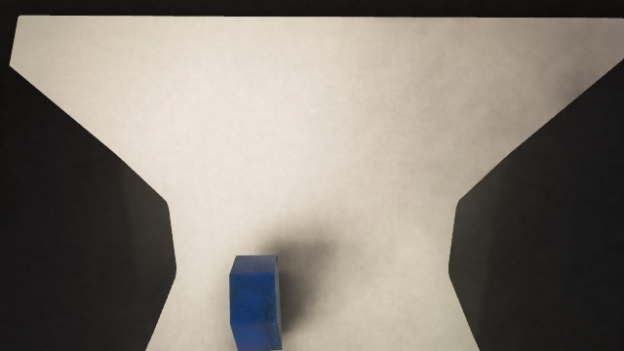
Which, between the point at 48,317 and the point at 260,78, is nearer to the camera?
the point at 48,317

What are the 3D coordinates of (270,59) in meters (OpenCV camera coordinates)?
(-0.012, -0.032, 0.145)

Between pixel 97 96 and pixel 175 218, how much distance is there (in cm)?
4.1

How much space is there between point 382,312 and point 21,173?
0.333 ft

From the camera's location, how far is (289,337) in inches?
4.81

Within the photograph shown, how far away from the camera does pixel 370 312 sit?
0.408ft

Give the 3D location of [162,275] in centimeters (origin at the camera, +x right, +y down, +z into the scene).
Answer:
(-1.9, 1.3, 6.7)

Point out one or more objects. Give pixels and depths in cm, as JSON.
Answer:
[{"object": "small blue block", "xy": [258, 308], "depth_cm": 9.9}]

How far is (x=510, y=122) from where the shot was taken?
0.141 metres

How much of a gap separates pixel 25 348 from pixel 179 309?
0.089m

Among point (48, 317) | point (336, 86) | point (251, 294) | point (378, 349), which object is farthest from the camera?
point (336, 86)

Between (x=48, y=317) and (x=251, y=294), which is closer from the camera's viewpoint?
(x=48, y=317)

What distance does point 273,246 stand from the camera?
0.129m

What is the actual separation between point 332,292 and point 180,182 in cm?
4.7

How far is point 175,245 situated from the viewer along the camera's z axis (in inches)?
5.04

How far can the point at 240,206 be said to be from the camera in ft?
0.432

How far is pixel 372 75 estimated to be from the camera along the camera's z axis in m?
0.144

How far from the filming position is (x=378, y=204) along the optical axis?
0.133 m
